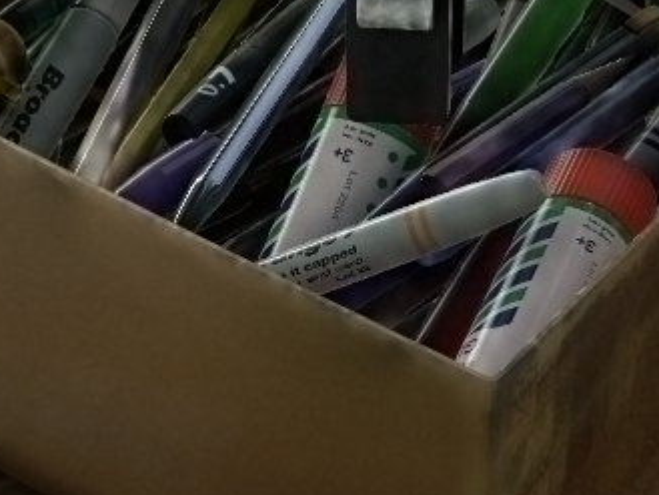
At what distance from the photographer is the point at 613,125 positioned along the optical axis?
47.21 inches

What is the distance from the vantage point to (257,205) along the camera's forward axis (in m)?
1.220

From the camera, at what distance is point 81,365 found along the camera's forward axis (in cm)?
114.8

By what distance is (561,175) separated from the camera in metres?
1.165

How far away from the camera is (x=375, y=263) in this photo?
1.152 meters

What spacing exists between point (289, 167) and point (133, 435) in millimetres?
86

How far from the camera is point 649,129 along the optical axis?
3.927 feet

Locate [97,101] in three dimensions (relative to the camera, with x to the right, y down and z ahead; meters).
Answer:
(-0.055, -0.034, 1.241)

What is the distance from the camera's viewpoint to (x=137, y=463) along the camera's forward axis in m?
1.158

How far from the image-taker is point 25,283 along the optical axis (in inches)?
44.97

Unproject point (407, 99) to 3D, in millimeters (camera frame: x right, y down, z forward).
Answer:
(16, -31, 1114)
